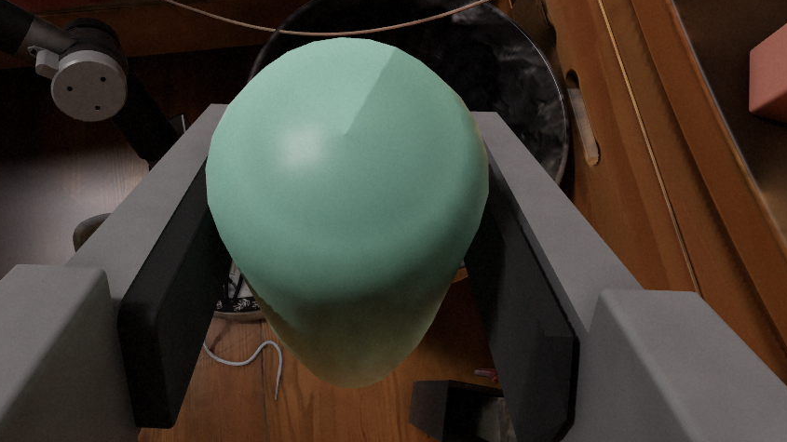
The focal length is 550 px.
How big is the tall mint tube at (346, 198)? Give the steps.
Actual size ≈ 2.7 cm
Edge pixels: (253, 297), (451, 89)
Apparent size = √((451 - 253)² + (297 - 89)²) = 287 px
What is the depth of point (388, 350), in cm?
7.3
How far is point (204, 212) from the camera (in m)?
0.054
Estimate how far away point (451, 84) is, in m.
0.610
